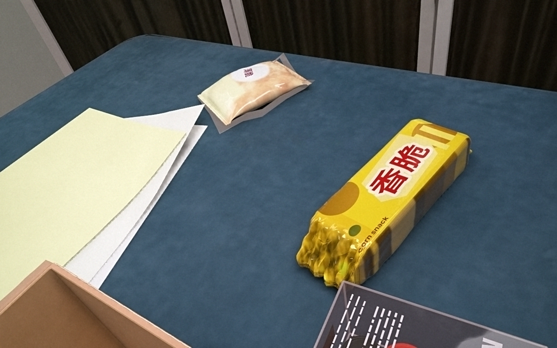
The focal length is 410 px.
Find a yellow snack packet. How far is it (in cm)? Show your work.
Location: (414, 160)
Edges: (354, 174), (413, 227)
Apparent span = √((413 - 354)² + (227 - 174)²) = 79 px
True span ≈ 6.6 cm
Depth = focal length × true span / apparent span = 410 × 6.6 / 79 = 34.3 cm
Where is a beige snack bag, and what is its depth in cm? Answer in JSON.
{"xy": [226, 98], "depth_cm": 52.6}
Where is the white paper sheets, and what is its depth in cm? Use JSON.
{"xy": [97, 261], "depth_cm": 39.3}
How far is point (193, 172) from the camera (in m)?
0.469
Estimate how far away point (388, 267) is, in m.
0.337
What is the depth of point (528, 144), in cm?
41.0
